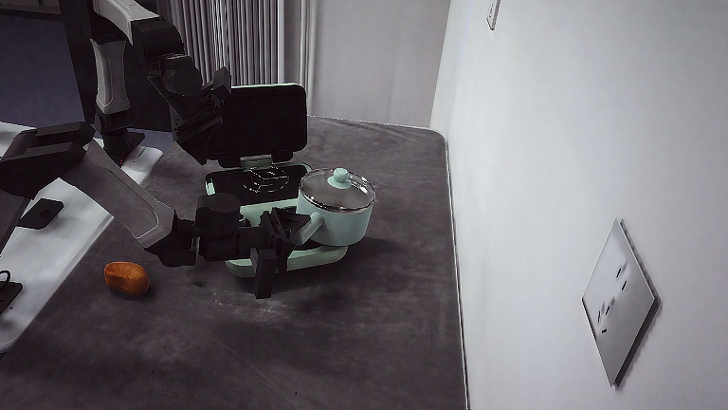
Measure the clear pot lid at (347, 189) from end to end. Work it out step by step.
Real size ≈ 15.7 cm
Opposite edges: (301, 189), (374, 189)
Apparent size = 374 − 301 = 73 px
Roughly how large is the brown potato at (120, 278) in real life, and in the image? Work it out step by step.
Real size ≈ 8.1 cm
Opposite edges: (105, 278), (148, 278)
Apparent size = 148 − 105 = 43 px
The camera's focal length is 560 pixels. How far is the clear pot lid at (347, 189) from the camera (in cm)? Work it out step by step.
Depth = focal length × real size / apparent size = 560 × 15.7 / 73 = 120.4 cm
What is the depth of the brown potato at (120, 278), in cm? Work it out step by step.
Depth = focal length × real size / apparent size = 560 × 8.1 / 43 = 105.5 cm
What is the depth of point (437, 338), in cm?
106.3
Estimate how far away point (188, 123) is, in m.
1.123
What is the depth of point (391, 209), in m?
1.391
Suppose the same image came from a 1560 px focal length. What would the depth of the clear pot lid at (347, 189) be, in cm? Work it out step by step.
Depth = focal length × real size / apparent size = 1560 × 15.7 / 73 = 335.5 cm
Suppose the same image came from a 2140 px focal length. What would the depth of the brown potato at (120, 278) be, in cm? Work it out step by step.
Depth = focal length × real size / apparent size = 2140 × 8.1 / 43 = 403.1 cm
